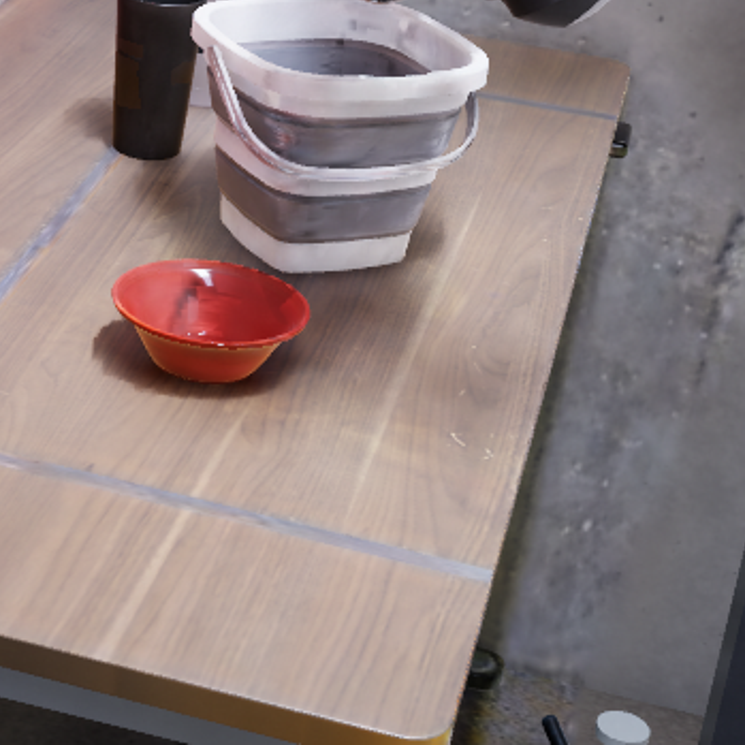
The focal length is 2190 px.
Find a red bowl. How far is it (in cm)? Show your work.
Pixel: (229, 325)
Edges: (121, 315), (302, 329)
Apparent size = √((302 - 121)² + (329 - 315)²) = 182 px
Actual size ≈ 14.4 cm
Distance from the camera = focal length · actual size / apparent size = 2190 · 14.4 / 182 = 173.3 cm
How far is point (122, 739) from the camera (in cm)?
275.7
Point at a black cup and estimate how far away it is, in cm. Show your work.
Pixel: (152, 90)
Edges: (115, 67), (194, 71)
Apparent size = √((194 - 115)² + (71 - 67)²) = 79 px
Actual size ≈ 7.8 cm
Distance from the camera = focal length · actual size / apparent size = 2190 · 7.8 / 79 = 216.2 cm
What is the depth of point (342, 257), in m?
1.983
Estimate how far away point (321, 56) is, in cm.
209.2
